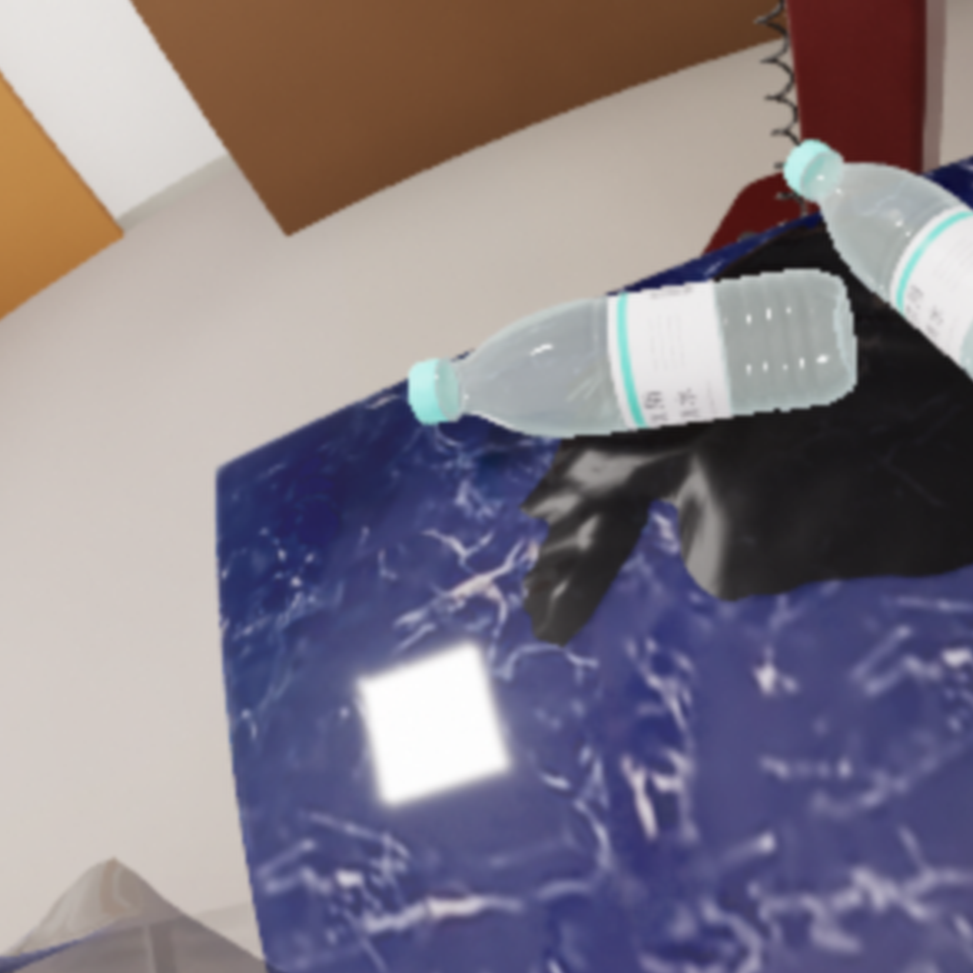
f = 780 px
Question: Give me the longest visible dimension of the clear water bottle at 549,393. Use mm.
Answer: 195mm

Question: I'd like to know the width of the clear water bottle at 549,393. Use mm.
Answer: 59mm

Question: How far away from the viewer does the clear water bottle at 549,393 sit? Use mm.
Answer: 341mm

